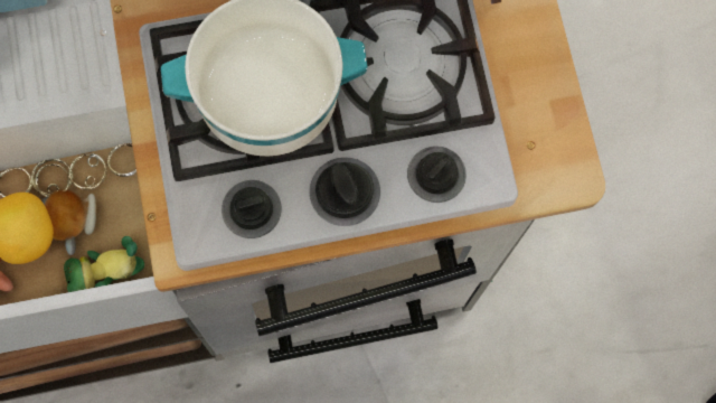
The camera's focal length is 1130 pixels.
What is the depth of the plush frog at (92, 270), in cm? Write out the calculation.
True span ≈ 6.6 cm
Edges: (66, 281), (135, 254)
Span in the image = √((135 − 66)² + (281 − 254)²) = 74 px
Depth = focal length × true span / span in the image = 1130 × 6.6 / 74 = 100.8 cm
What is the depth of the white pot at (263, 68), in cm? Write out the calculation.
True span ≈ 12.8 cm
Edges: (203, 20), (328, 120)
Span in the image = √((328 − 203)² + (120 − 20)²) = 160 px
Depth = focal length × true span / span in the image = 1130 × 12.8 / 160 = 90.4 cm
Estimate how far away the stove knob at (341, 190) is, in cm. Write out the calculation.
True span ≈ 4.9 cm
Edges: (315, 190), (374, 190)
Span in the image = 374 − 315 = 59 px
Depth = focal length × true span / span in the image = 1130 × 4.9 / 59 = 93.8 cm
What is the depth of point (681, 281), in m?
1.537
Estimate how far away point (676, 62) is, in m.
1.625
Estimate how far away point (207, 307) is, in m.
1.006
